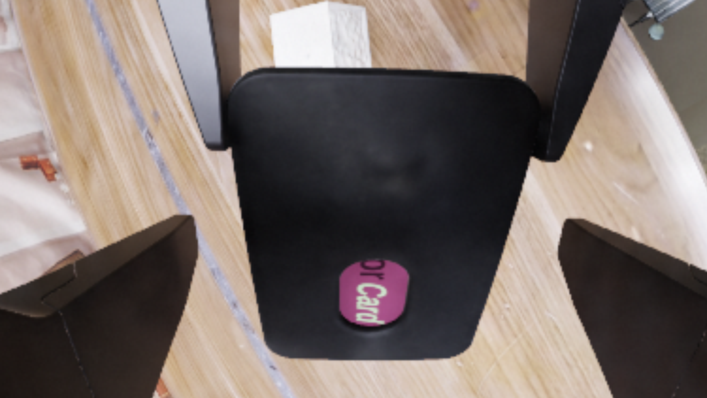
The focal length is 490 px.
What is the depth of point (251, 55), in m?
0.437
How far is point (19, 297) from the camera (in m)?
0.060
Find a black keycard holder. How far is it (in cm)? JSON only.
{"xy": [372, 131], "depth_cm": 9.8}
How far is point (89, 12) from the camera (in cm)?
57.3
